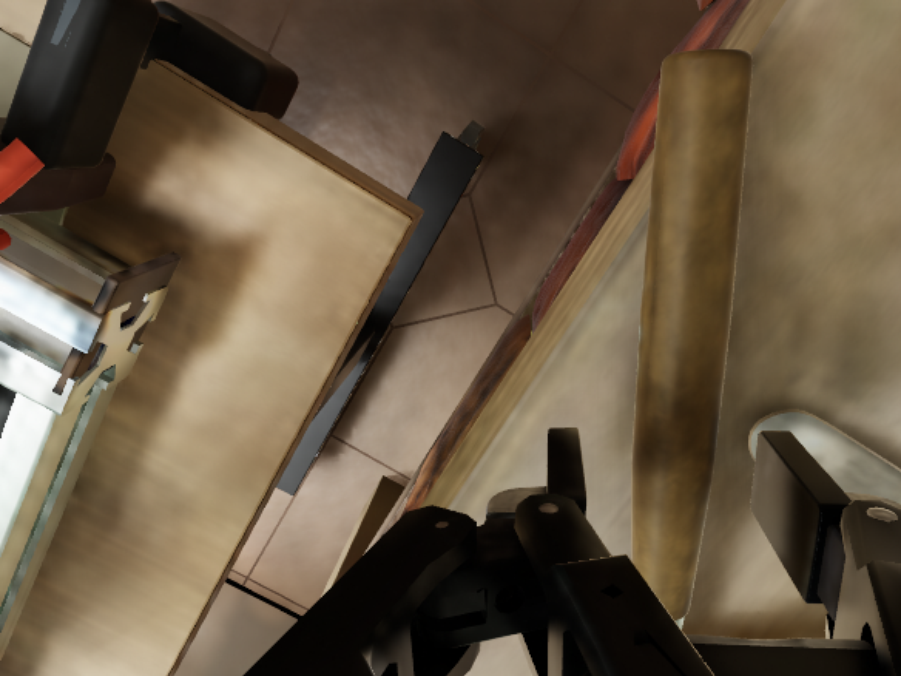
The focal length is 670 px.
Need to know: does aligning with point 616,263 require a leftward move of the jaws?
yep
Need to know: does aligning with point 196,548 require a leftward move of the jaws?
yep
Need to know: does aligning with point 195,326 require a leftward move of the jaws?
yep
What vertical jog, in the end effector's frame, puts the fingertips in line with point 196,548?
down 0.086 m
how far forward must the claw go to be level with point 196,548
0.085 m
